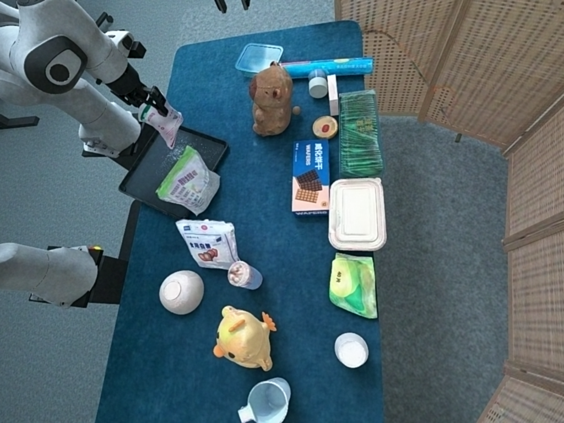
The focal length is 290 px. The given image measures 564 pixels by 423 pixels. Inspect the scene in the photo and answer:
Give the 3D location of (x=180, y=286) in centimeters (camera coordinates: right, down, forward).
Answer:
(-25.9, 19.1, 74.3)

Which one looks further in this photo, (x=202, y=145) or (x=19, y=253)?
(x=202, y=145)

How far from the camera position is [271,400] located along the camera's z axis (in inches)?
26.23

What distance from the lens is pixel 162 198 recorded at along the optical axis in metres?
0.77

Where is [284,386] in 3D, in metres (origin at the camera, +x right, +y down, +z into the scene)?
(0.005, 0.371, 0.619)

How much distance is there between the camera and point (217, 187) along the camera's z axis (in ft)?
2.89

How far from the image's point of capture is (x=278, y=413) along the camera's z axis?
2.016 ft

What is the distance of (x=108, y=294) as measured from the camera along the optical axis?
3.001 feet

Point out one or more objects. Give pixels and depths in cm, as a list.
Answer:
- green box (365, 159): 73.9 cm
- yellow toy chick (247, 342): 55.1 cm
- green tissue pack (345, 286): 68.2 cm
- white bag (218, 248): 71.1 cm

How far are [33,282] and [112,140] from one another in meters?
0.48

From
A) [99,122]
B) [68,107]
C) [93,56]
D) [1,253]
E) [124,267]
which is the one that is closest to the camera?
[93,56]

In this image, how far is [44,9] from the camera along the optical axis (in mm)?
502

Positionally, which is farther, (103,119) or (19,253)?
(103,119)

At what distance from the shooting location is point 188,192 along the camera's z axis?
80.2cm

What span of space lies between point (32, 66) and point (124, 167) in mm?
646

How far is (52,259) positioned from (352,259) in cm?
77.5

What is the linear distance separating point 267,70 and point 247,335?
64.2cm

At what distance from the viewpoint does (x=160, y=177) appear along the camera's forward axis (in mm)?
945
